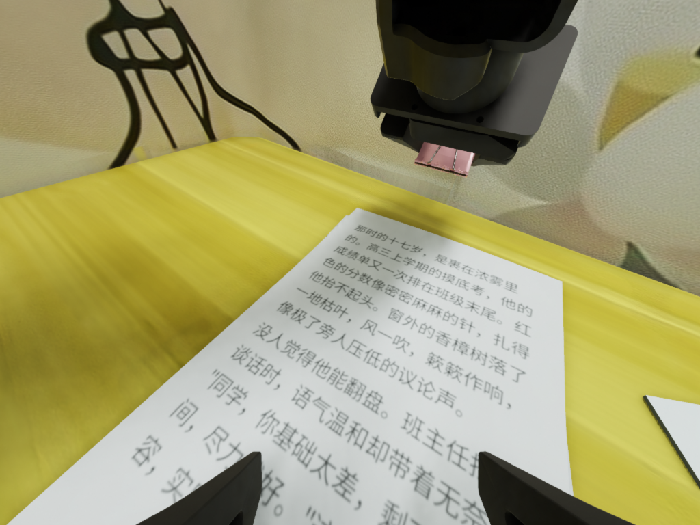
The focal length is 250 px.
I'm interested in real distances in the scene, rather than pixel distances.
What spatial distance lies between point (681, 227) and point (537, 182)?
0.373 feet

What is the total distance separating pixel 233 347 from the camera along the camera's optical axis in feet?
0.539

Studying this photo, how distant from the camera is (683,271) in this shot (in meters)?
0.235

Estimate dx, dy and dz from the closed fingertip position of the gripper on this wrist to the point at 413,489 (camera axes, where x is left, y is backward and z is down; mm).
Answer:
(-23, -35, 37)

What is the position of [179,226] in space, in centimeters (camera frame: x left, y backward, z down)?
(17.4, -25.9, -3.7)

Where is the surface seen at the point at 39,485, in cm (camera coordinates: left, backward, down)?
(14.1, -11.6, 10.2)

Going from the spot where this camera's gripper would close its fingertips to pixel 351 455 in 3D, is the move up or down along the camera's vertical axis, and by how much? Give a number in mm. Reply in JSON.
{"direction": "down", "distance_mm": 28}

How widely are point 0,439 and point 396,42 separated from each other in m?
0.276

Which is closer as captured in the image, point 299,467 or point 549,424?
point 299,467

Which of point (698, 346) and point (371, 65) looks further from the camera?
point (371, 65)

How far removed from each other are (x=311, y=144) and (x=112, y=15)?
25.6 cm

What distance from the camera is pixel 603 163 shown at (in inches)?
8.83

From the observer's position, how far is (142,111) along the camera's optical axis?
342 millimetres

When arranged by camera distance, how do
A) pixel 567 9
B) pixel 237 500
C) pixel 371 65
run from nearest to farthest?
pixel 237 500, pixel 567 9, pixel 371 65

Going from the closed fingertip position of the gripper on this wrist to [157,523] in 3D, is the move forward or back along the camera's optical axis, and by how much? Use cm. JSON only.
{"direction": "back", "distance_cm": 3.7}

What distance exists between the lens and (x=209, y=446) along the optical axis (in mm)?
126

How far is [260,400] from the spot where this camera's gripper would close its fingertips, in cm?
8.2

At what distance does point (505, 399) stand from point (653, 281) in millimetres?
227

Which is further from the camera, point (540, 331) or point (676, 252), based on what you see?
point (676, 252)

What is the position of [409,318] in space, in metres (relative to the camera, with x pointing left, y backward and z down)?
(-0.045, -0.189, 0.041)

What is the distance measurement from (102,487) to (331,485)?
0.335 ft

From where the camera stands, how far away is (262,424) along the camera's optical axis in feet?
0.441

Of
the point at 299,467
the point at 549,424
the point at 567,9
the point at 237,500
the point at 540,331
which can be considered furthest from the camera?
the point at 540,331

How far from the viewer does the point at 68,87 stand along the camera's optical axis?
0.282m

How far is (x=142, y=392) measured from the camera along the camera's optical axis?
146mm

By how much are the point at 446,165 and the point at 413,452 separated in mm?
224

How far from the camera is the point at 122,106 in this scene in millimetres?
323
